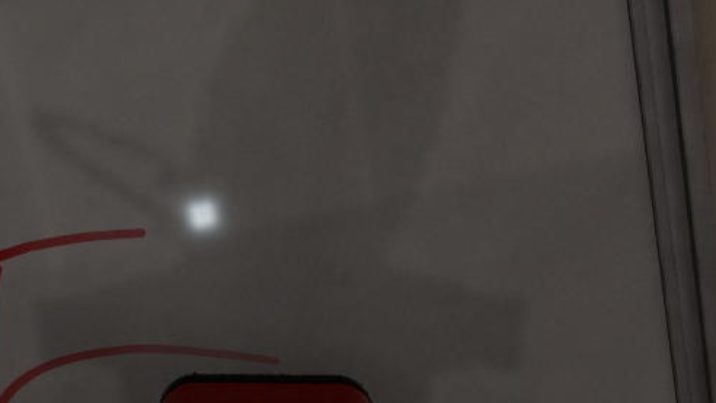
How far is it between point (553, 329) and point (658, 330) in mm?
38

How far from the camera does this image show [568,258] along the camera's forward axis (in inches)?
9.26

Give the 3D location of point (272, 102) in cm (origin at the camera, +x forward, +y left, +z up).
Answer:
(20.4, 3.1, 3.3)

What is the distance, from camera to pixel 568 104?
22.7 cm

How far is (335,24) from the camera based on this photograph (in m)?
0.205

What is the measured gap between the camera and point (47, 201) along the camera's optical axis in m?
0.190

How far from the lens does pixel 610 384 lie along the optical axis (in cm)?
24.6

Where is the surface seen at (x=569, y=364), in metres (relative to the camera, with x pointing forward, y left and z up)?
(0.242, -0.073, -0.060)

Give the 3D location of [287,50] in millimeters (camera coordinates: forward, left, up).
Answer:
(203, 26, 50)

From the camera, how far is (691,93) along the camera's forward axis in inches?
9.08

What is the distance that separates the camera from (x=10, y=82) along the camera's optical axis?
0.183 m

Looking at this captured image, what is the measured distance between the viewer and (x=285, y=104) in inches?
8.07

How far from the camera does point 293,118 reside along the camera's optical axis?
20.6 cm

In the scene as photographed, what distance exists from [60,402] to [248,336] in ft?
0.244
